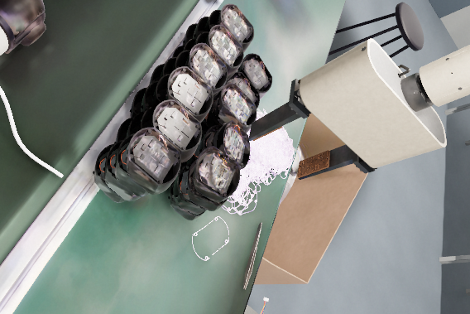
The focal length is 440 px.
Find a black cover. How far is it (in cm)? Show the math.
Location: (227, 175)
Edge pixels: (196, 162), (236, 189)
Size in the image = √((236 - 196)² + (189 - 162)²) = 48 px
Real size ≈ 7.5 cm
Distance = focal length · real size / size in the image = 440 · 7.5 / 48 = 68.8 cm
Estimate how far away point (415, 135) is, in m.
0.446
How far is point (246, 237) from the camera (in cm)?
84.8
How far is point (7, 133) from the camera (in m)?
0.588
